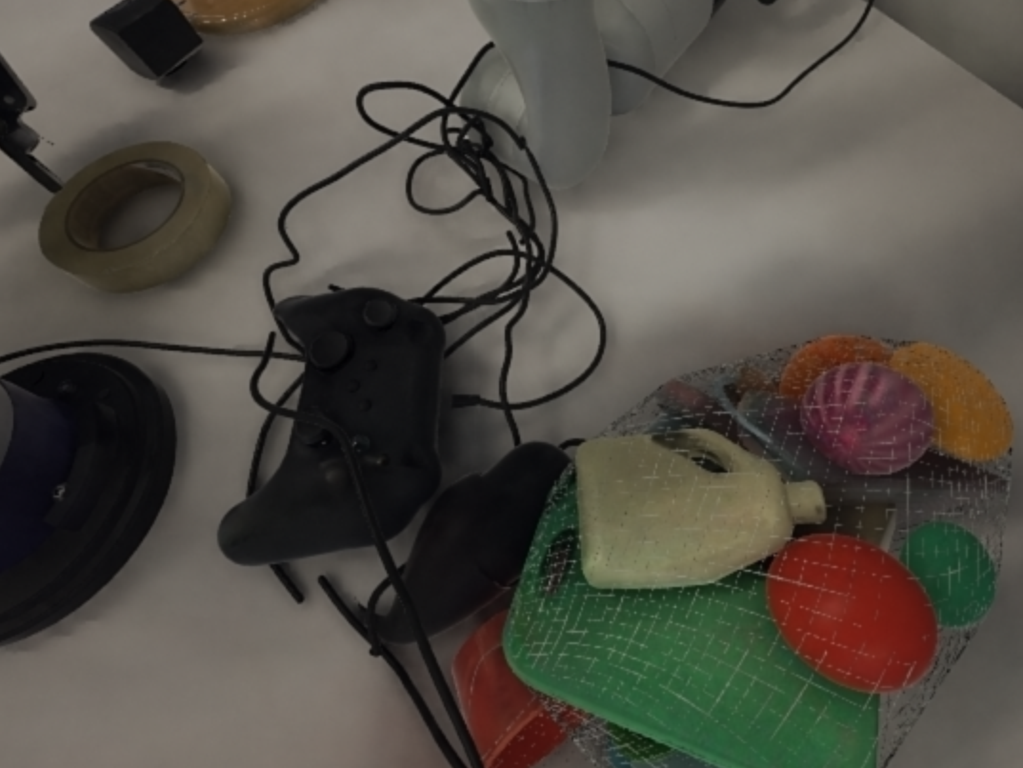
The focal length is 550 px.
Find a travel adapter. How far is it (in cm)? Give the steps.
Pixel: (164, 42)
Edge pixels: (120, 60), (178, 2)
Apparent span = sqrt((178 - 120)^2 + (60 - 2)^2) = 82 px
Real span ≈ 7.0 cm
Depth = focal length * real span / apparent span = 550 * 7.0 / 82 = 47.0 cm
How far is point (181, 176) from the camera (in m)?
0.390
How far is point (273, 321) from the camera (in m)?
0.359
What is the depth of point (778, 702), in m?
0.185
